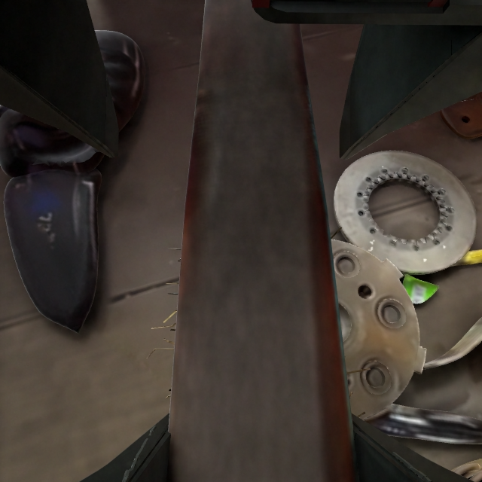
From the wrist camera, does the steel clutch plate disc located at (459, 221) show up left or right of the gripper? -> I'm going with right.
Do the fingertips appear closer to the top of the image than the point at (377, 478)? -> Yes.
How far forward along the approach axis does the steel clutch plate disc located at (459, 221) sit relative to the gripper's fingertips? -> 19.4 centimeters along the approach axis.
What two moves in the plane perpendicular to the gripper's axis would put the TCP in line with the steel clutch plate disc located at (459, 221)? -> You'd move 16.0 centimeters right and 5.0 centimeters down.
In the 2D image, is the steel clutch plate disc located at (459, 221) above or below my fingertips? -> The steel clutch plate disc located at (459, 221) appears above the fingertips in the 2D image.
